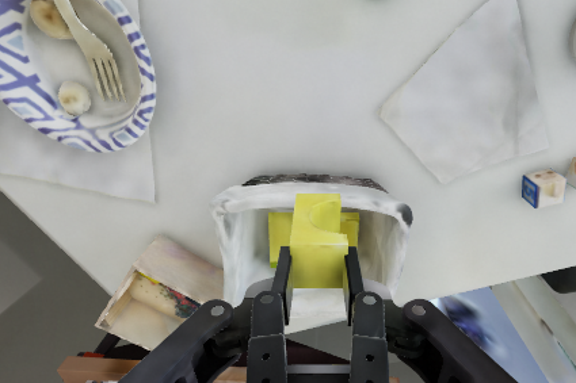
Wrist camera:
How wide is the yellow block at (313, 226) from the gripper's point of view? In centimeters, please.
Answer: 2.9 cm
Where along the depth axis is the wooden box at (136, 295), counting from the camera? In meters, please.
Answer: 0.446 m
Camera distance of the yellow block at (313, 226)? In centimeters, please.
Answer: 16.8 cm
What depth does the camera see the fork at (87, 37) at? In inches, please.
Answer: 10.2 in
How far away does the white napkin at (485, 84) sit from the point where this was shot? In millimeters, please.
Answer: 286 mm
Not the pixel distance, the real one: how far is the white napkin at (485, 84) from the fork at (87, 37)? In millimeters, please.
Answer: 351 mm
